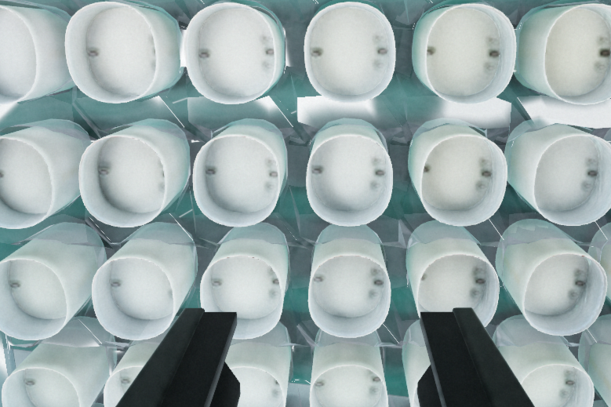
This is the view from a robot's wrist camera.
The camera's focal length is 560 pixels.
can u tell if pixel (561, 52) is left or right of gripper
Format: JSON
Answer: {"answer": "right"}
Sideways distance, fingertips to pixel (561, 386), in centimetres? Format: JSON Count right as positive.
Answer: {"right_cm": 8.5}
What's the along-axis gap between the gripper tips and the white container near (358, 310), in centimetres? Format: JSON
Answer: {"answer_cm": 6.3}
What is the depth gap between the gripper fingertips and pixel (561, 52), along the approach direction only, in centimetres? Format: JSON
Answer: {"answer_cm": 6.5}
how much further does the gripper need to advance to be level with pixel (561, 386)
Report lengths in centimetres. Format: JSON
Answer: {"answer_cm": 6.4}
